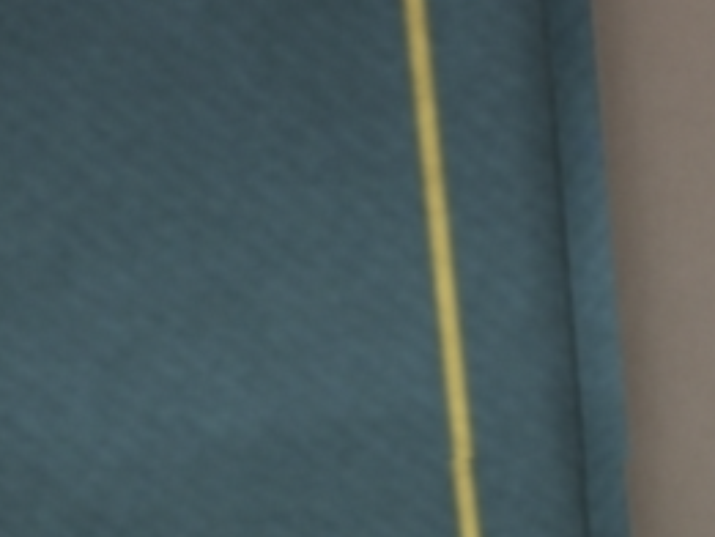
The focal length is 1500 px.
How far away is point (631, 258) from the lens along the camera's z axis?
20.5cm

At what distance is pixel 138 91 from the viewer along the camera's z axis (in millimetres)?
189

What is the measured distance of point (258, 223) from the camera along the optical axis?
7.54 inches

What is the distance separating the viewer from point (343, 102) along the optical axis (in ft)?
0.617

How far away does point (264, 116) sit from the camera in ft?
0.619

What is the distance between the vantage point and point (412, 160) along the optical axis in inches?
7.45

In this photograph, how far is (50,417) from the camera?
0.198 metres

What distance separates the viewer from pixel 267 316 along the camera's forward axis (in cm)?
19.4
